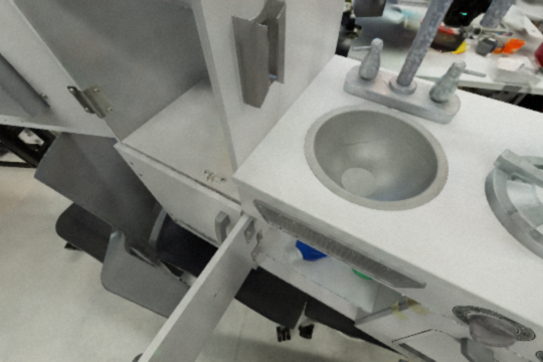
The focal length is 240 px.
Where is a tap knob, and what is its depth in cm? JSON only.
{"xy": [455, 71], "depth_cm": 28.3}
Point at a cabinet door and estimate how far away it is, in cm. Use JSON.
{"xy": [198, 325], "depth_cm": 32.7}
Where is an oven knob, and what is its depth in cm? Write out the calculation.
Position in the image: (479, 327)
Edges: (489, 345), (494, 318)
Size in the image = √((494 − 489)² + (345 − 318)²) = 27 px
True size ≈ 2.5 cm
Depth = focal length × true size / size in the image = 240 × 2.5 / 27 = 22.2 cm
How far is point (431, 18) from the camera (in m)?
0.257
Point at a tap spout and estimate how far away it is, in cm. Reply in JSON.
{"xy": [424, 39], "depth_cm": 27.4}
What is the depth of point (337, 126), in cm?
33.1
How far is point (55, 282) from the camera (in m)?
0.995
